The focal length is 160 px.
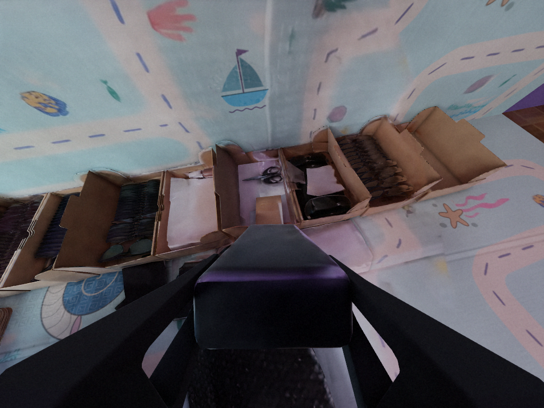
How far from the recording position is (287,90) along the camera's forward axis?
36.5 centimetres

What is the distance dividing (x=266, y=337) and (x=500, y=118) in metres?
1.14

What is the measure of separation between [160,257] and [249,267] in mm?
424

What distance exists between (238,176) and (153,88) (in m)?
0.27

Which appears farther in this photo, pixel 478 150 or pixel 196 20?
pixel 478 150

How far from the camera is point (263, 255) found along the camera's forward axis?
0.324ft

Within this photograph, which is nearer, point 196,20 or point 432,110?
point 196,20

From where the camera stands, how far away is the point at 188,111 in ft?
1.19

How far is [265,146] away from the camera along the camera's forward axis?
518 millimetres

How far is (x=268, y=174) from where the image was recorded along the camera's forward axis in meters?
0.50

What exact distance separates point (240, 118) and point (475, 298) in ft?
2.26

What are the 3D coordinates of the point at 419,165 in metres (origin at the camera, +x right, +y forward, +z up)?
(0.401, 0.439, 0.104)

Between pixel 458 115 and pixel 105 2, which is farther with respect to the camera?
pixel 458 115

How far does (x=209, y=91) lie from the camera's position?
334 mm

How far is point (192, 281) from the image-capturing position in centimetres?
7.4

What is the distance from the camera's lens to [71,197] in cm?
38.6

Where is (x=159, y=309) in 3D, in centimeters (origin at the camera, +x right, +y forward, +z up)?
(-3.7, 5.4, -3.5)
